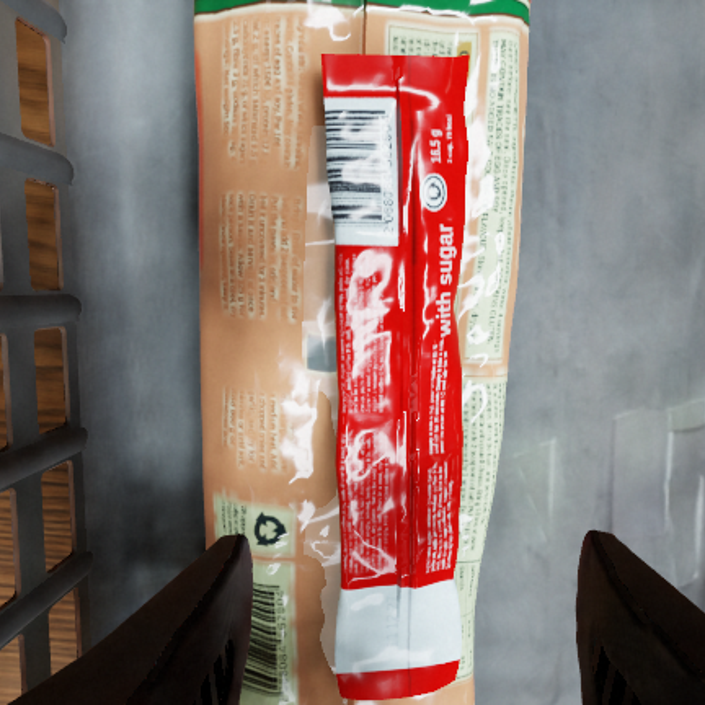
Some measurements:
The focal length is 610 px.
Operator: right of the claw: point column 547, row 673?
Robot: Yes.
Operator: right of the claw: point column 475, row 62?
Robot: Yes.
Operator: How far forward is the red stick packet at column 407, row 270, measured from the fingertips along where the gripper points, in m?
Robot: About 0.059 metres.
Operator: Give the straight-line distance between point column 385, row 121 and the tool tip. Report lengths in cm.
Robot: About 9.2 centimetres.
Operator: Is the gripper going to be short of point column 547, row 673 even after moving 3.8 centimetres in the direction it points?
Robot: Yes.
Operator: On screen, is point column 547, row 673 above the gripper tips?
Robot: No.
